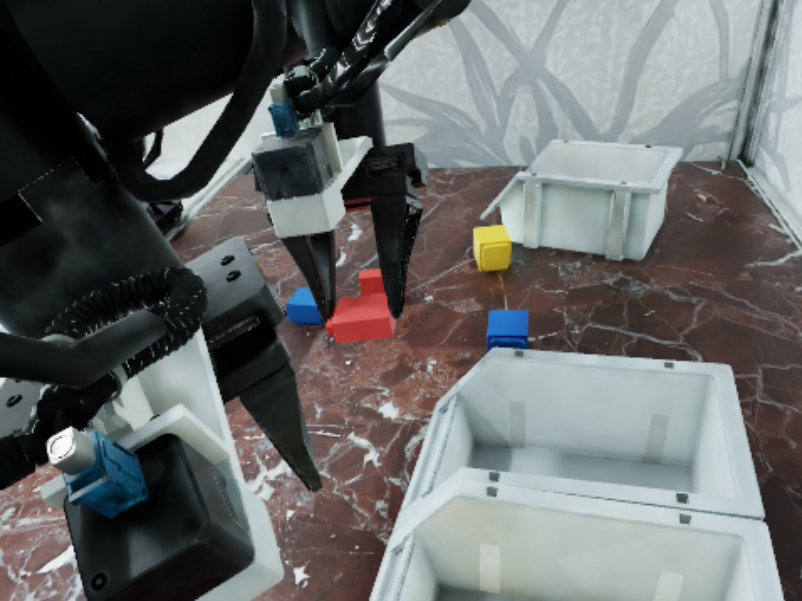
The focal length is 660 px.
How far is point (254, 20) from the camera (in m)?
0.160
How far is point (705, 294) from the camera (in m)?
0.604
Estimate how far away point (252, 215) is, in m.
0.859
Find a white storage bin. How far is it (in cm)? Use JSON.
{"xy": [574, 418], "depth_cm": 43.0}
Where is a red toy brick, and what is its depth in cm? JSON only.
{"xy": [364, 318], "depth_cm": 41.9}
